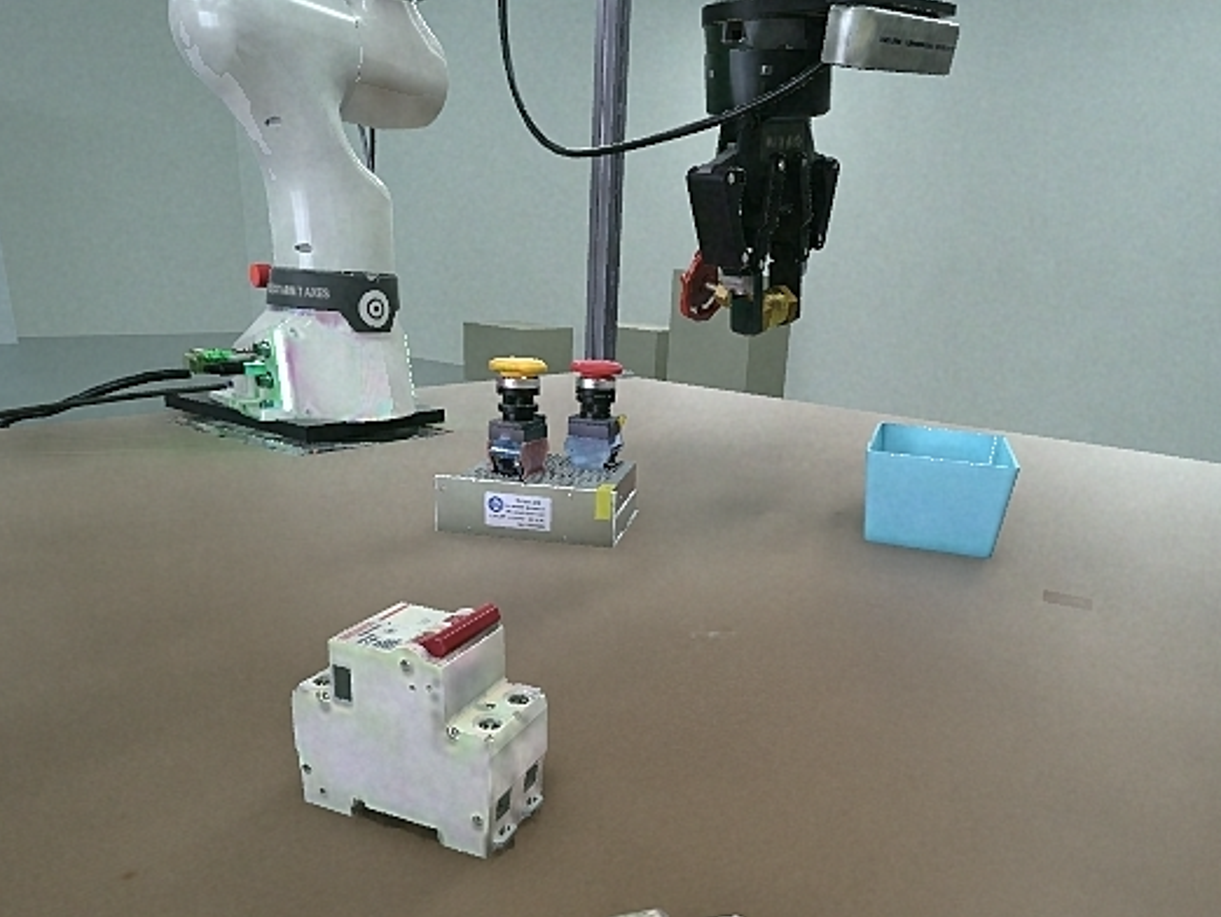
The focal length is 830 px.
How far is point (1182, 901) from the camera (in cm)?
27.1
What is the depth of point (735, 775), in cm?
32.2
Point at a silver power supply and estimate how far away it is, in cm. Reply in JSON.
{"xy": [541, 508], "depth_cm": 56.8}
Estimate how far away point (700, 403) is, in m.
1.238
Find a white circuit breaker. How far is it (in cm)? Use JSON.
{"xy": [415, 705], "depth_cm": 25.9}
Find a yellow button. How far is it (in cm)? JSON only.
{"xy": [522, 436], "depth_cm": 56.6}
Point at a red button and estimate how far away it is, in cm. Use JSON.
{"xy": [599, 426], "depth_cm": 60.1}
